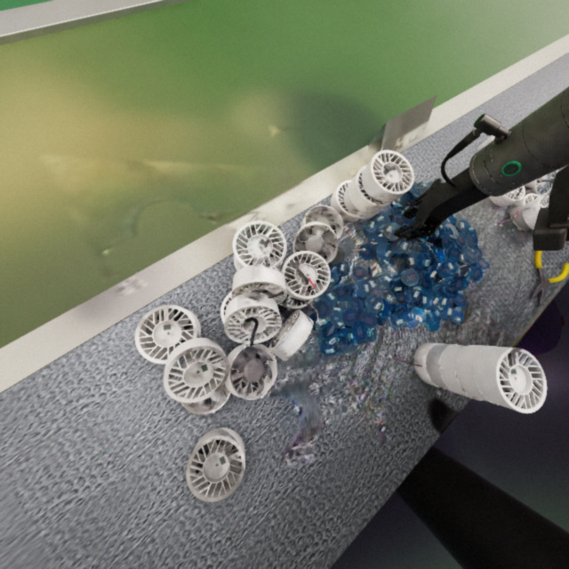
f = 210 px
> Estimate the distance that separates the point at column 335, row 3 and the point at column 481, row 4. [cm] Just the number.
53.2
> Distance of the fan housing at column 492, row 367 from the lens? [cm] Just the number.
25.8
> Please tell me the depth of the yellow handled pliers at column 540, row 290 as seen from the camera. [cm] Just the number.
45.6
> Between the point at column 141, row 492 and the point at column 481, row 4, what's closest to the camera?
point at column 141, row 492
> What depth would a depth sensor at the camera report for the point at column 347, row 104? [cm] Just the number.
48.7
